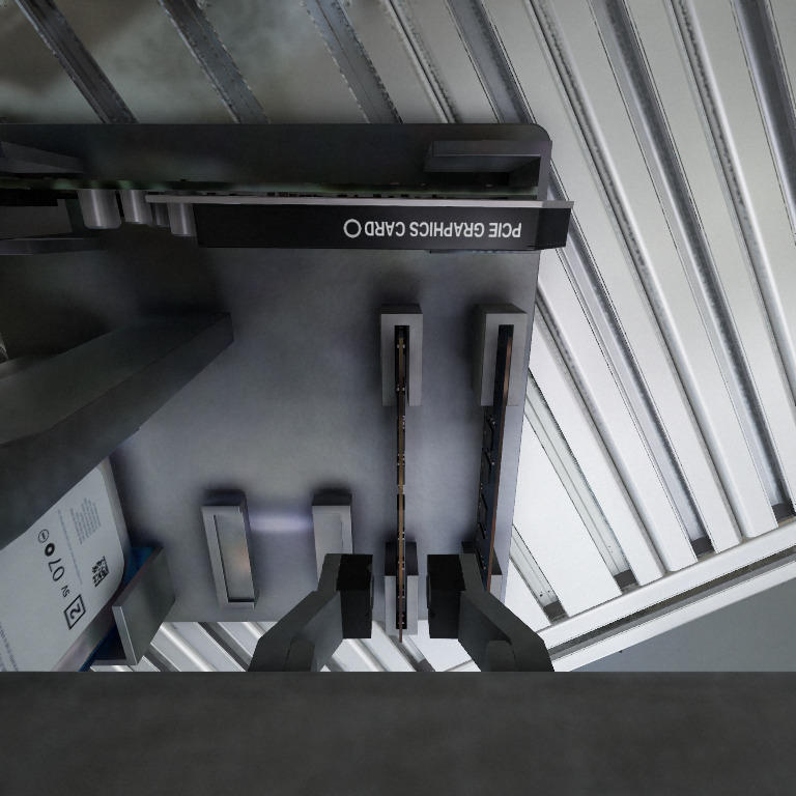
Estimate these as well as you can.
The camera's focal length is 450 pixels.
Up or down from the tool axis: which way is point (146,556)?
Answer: Down.
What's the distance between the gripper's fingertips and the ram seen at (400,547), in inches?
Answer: 1.3 inches.
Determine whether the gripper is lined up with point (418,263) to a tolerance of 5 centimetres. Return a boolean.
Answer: False
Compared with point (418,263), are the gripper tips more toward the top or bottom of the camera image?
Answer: Bottom.
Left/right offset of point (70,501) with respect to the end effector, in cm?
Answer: 12.1 centimetres left.
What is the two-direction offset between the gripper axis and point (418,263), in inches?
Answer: 0.3 inches right and 3.5 inches up.
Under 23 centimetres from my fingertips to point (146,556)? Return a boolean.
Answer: True
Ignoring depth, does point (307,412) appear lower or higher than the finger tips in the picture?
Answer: Higher.
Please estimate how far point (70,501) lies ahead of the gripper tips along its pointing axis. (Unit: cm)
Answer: 2.7 centimetres.
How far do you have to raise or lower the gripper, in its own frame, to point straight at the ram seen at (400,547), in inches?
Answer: 0.7 inches down.
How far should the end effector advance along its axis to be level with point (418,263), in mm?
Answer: 60 millimetres.
